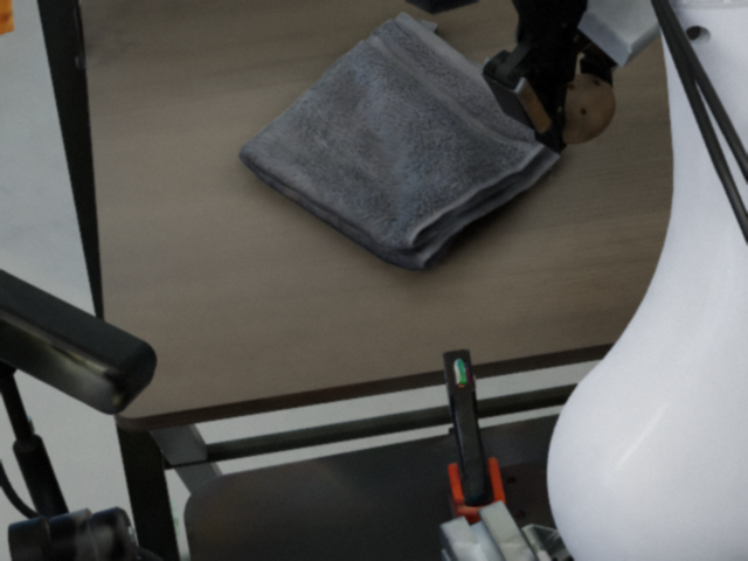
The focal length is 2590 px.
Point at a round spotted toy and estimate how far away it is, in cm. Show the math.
Pixel: (595, 117)
Edges: (587, 141), (592, 74)
Apparent size = sqrt((592 - 587)^2 + (141 - 74)^2) = 67 px
Physical size ≈ 4.5 cm
Depth = focal length * physical size / apparent size = 2590 * 4.5 / 67 = 174.0 cm
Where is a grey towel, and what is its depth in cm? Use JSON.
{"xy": [390, 145], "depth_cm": 178.7}
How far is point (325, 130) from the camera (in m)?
1.810
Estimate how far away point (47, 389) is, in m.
2.618
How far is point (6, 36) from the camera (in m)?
2.966
